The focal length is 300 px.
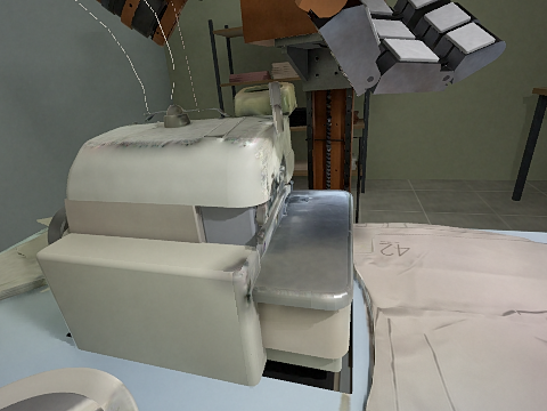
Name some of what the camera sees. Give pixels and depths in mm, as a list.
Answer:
- cream overlock sewing machine (172, 199): 253 mm

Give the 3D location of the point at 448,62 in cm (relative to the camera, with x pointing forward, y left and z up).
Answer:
(22.7, -12.9, 10.6)

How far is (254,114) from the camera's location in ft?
1.031

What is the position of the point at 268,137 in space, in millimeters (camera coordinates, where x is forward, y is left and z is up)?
(255, 5, 58)

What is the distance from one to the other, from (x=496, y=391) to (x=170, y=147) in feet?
1.093

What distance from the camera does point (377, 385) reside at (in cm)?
25.2

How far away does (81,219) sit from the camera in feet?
0.950

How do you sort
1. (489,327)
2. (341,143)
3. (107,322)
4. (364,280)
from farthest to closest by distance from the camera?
(341,143), (364,280), (489,327), (107,322)

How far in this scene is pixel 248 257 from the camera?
9.38 inches

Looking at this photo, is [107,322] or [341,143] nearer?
[107,322]

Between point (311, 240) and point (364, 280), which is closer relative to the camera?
point (311, 240)

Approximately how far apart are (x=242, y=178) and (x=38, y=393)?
0.184m

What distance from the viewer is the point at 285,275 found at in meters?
0.248

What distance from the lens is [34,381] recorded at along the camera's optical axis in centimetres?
16.9

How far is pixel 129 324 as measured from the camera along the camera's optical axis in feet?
0.889

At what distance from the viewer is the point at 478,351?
275 millimetres

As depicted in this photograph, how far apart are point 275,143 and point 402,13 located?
159 millimetres

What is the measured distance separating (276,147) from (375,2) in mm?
146
